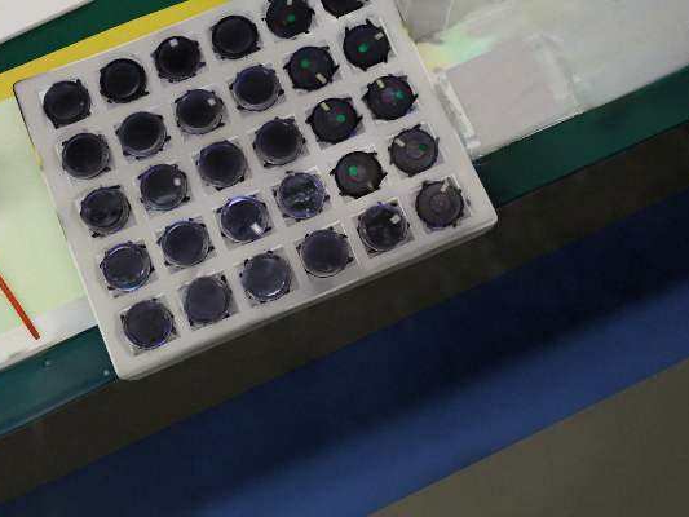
Q: Has the square sheet @ [498, 94] got more than 40 cm of space between it and the camera? Yes or no?
A: yes
Q: Has the white tray @ [283, 238] got more than 50 cm of space between it and the camera? Yes or no?
A: yes
Q: Has the spot at [127, 202] got more than 50 cm of space between it and the camera? Yes or no?
A: yes
Q: Has the spot at [119, 388] got more than 93 cm of space between it and the camera? Yes or no?
A: yes
Q: Has the spot at [92, 202] got more than 60 cm of space between it and the camera? Yes or no?
A: yes
Q: Has the spot at [619, 286] got more than 120 cm of space between it and the camera? Yes or no?
A: yes
Q: Of the spot at [345, 234] and the spot at [516, 345], which sits deeper in the scene? Answer in a sentence.
A: Checking the spot at [345, 234] against the spot at [516, 345], the farther from the camera turns out to be the spot at [516, 345].
